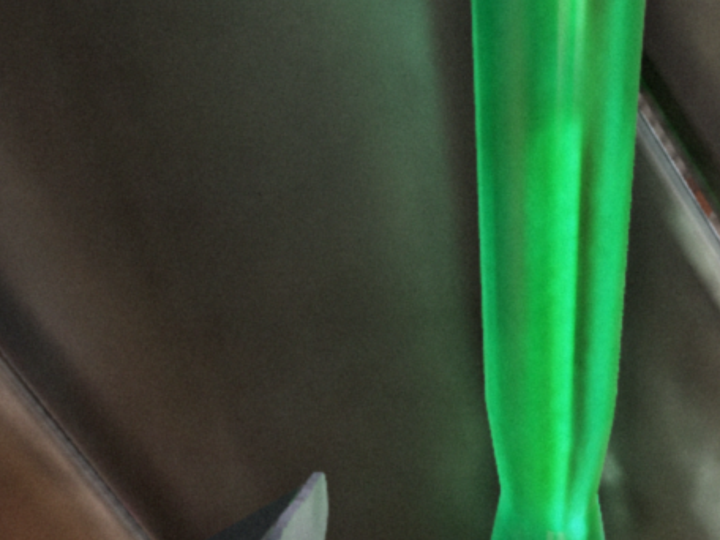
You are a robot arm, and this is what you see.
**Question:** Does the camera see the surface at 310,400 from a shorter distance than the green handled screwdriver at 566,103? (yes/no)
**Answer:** no

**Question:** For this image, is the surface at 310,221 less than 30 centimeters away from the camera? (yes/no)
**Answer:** yes

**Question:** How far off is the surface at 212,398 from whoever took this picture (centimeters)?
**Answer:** about 12.5 centimeters

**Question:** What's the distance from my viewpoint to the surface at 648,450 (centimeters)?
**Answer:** about 11.9 centimeters

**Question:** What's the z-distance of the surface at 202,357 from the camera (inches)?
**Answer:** about 4.9 inches

